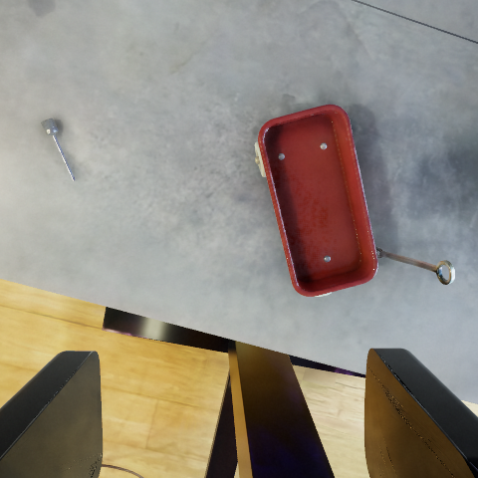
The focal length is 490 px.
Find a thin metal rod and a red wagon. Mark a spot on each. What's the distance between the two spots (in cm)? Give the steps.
Thin metal rod: at (47, 123), depth ~ 28.2 cm
Red wagon: at (307, 206), depth ~ 28.0 cm
Gap across the image ~ 15.8 cm
Depth gap = 28.2 - 28.0 = 0.2 cm
Straight-line distance = sqrt(gap across the image**2 + depth gap**2) = sqrt(15.8**2 + 0.2**2) = 15.8 cm
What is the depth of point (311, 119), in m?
0.271
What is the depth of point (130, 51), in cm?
28.4
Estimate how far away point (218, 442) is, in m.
1.028
